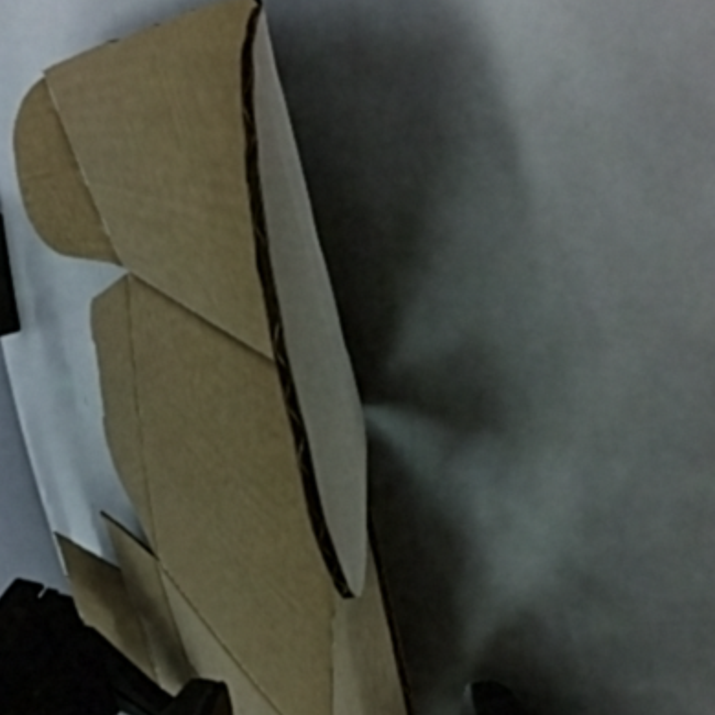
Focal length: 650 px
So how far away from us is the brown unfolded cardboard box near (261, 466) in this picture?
12.4 centimetres
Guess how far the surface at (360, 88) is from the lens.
8.0 centimetres
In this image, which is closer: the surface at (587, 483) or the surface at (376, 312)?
The surface at (587, 483)
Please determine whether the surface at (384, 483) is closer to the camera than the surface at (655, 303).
No
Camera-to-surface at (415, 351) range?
8.4 centimetres
